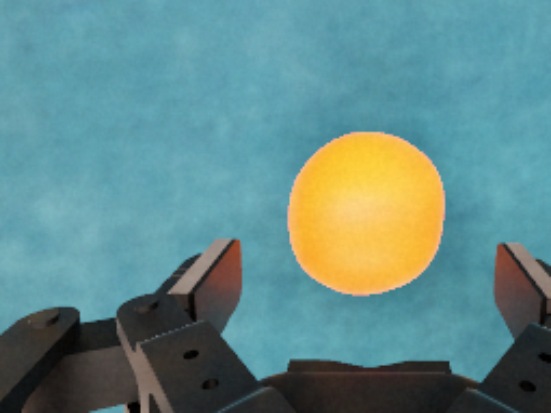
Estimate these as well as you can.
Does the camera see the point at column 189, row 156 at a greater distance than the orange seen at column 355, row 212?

Yes.

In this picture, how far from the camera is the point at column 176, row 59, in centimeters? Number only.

24.2

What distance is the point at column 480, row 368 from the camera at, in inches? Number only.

10.3

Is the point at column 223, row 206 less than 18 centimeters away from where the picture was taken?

No.

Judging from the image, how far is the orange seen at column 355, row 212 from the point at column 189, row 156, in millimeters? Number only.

121

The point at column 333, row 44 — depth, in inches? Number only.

8.7

